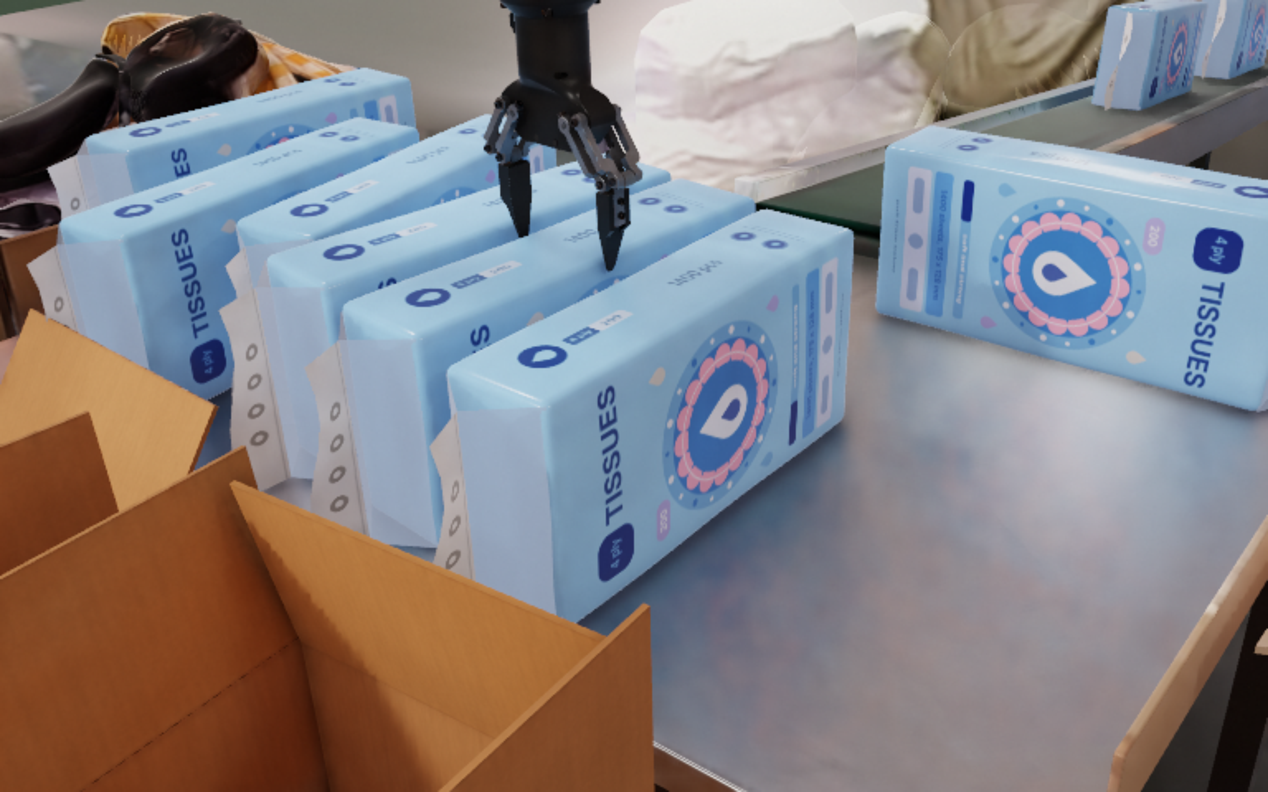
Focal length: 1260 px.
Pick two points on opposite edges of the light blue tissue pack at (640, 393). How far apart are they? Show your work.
Actual span ~ 17.5 cm
Endpoints: (591, 296), (706, 522)
Span in the image = sqrt((706 - 591)**2 + (522 - 296)**2) = 254 px
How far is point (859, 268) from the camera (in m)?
1.28
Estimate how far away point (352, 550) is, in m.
0.65
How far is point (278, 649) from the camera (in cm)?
74.8
